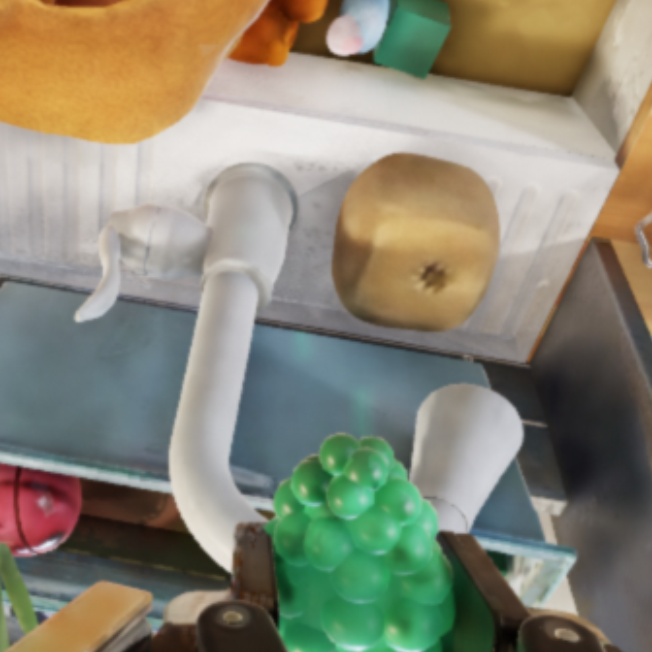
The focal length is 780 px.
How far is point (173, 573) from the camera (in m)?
0.352
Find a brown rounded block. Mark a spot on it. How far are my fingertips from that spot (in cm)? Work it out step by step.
Where the fingertips would meet: at (348, 563), depth: about 16.7 cm
Brown rounded block: at (425, 216), depth: about 32.2 cm
Forward = object depth - fingertip depth = 32.2 - 16.7 = 15.5 cm
Right of the fingertips: about 5.8 cm
Down from the fingertips: about -10.5 cm
Total distance = sqrt(forward^2 + right^2 + down^2) = sqrt(15.5^2 + 5.8^2 + (-10.5)^2) = 19.6 cm
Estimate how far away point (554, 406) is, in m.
0.388
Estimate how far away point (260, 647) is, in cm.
11.0
